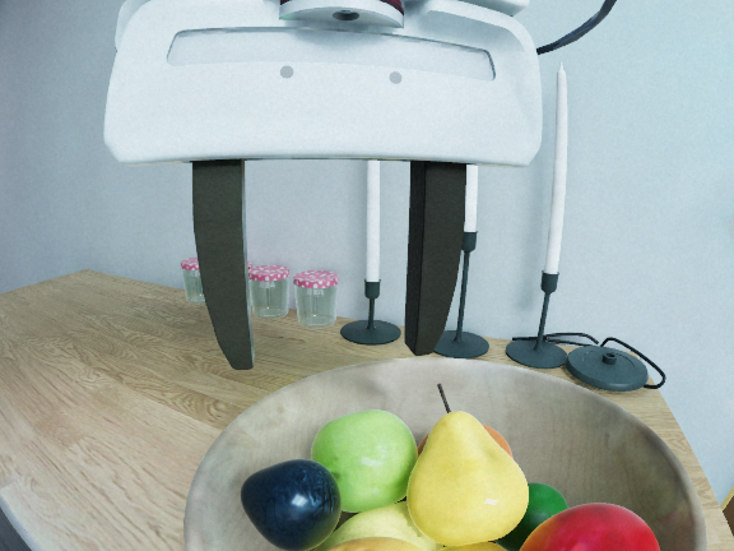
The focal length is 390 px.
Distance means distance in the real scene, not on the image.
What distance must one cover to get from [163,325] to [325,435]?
0.580 metres

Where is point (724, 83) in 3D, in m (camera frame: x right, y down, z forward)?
(0.634, -0.335, 0.422)

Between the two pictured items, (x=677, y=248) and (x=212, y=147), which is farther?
(x=677, y=248)

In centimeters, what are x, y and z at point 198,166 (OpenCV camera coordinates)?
(-6.9, -4.4, 14.6)

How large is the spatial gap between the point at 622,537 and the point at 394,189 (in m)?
0.634

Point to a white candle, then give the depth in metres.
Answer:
(374,274), 0.667 metres

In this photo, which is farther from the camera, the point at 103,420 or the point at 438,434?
the point at 103,420

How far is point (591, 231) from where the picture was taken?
584 mm

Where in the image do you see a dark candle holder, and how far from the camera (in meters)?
[534, 357], 0.586 meters

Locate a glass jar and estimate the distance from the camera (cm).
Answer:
(265, 301), 74.1 cm

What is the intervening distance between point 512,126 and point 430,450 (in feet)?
0.603

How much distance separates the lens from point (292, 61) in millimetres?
140

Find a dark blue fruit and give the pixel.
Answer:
[298,518]

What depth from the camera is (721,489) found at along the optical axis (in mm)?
560

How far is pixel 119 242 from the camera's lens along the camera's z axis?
1001 mm

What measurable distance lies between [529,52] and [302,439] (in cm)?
30.5

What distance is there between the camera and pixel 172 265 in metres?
0.931

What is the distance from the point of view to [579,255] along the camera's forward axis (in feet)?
1.974

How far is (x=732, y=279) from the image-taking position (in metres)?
0.497

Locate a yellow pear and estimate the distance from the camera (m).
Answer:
[446, 480], 0.191 m

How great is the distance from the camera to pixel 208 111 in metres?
0.135
